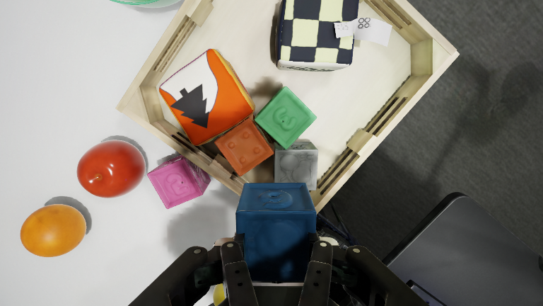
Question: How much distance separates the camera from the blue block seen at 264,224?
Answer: 17.8 centimeters

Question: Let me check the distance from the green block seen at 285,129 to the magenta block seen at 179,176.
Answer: 14.7 centimeters

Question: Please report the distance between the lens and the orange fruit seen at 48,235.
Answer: 33.7 centimeters

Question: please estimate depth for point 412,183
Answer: 118.4 centimeters

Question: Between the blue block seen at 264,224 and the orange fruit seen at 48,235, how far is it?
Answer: 33.0 centimeters

